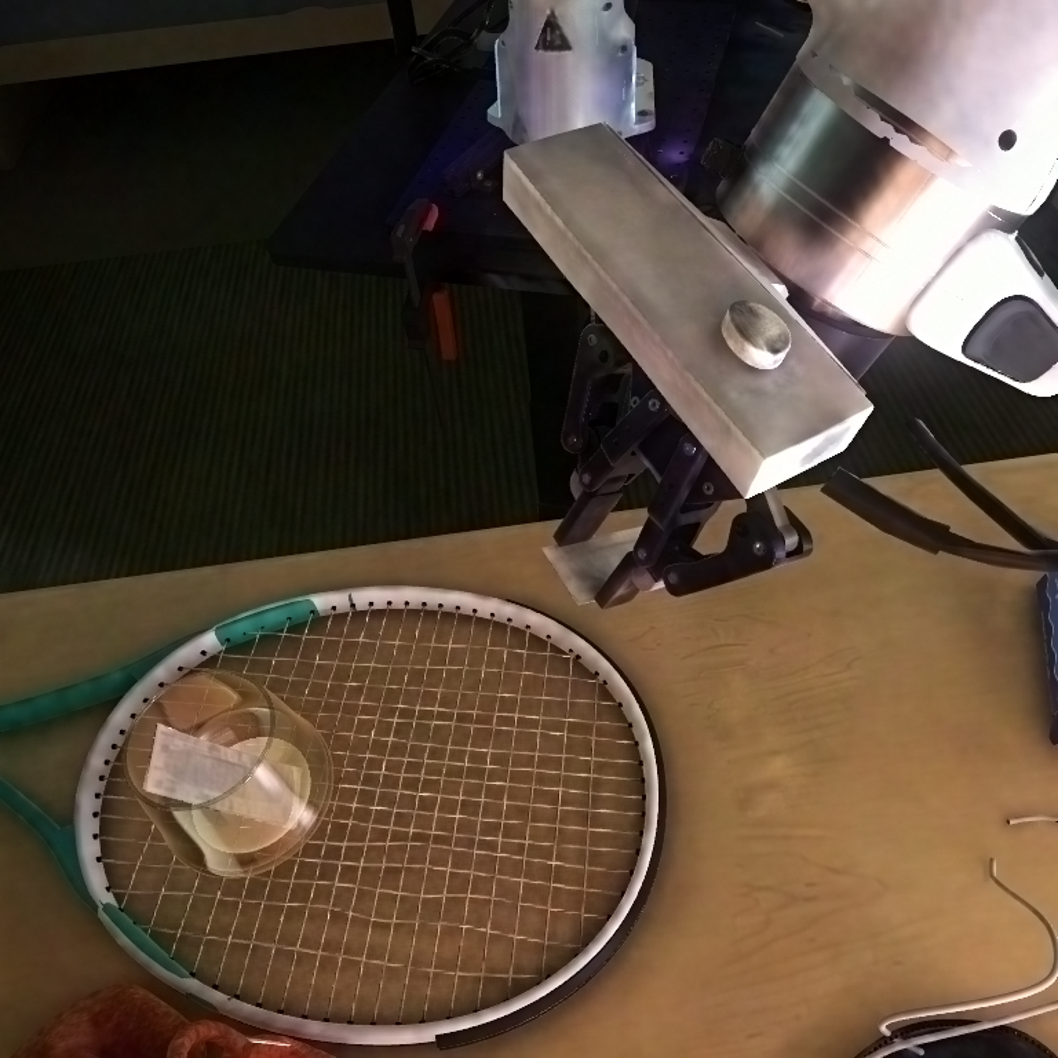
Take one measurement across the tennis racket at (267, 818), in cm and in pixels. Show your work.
Physical size ≈ 37.6 cm
Endpoints: (22, 818), (666, 818)
Size in pixels = 666 - 22 = 644 px
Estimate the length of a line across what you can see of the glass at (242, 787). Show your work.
Physical size ≈ 11.2 cm
Endpoints: (172, 682), (289, 857)
Size in pixels = sqrt((289 - 172)^2 + (857 - 682)^2) = 211 px
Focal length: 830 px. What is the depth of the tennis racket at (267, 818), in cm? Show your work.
Depth = focal length * physical size / size in pixels = 830 * 37.6 / 644 = 48.5 cm
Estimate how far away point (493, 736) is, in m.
0.53
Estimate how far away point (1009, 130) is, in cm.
22.1
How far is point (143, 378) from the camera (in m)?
1.97
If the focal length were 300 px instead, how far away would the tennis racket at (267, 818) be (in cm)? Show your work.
Depth = focal length * physical size / size in pixels = 300 * 37.6 / 644 = 17.5 cm
